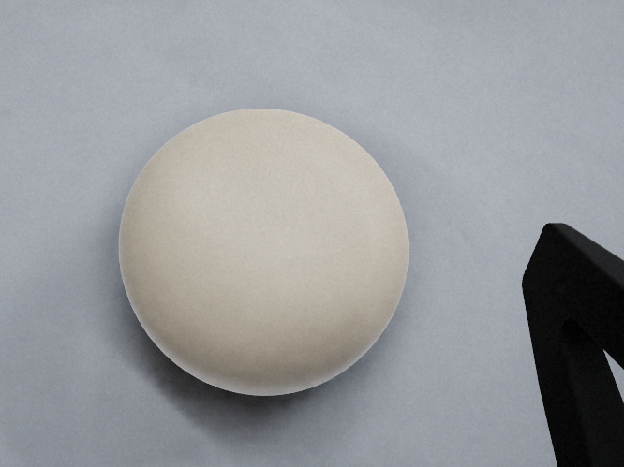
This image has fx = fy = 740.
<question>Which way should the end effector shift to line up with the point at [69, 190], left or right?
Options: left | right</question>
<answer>left</answer>
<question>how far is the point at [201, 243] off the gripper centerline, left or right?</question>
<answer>left: 0.5 cm</answer>
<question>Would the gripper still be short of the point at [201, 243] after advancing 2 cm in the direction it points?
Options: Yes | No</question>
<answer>Yes</answer>
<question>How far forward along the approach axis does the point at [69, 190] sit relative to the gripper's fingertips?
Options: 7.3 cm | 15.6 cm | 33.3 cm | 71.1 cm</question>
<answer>7.3 cm</answer>
